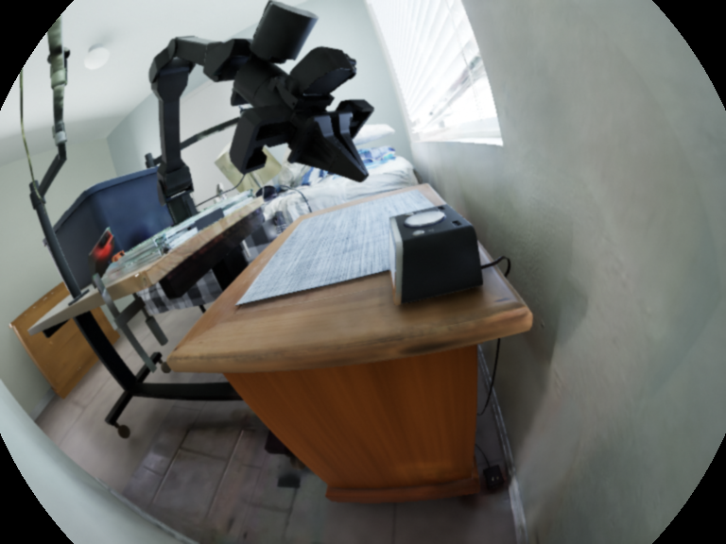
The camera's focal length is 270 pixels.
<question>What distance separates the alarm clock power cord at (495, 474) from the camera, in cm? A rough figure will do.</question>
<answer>roughly 51 cm</answer>
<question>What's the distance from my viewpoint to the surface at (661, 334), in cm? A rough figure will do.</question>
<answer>roughly 10 cm</answer>
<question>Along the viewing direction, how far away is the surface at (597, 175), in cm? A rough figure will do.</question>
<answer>roughly 15 cm</answer>
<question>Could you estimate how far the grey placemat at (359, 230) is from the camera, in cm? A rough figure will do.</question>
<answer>roughly 51 cm</answer>
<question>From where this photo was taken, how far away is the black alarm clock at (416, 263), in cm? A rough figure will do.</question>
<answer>roughly 23 cm</answer>
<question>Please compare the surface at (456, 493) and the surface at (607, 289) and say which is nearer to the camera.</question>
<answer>the surface at (607, 289)</answer>
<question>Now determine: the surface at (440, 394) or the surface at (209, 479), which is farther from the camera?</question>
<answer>the surface at (209, 479)</answer>
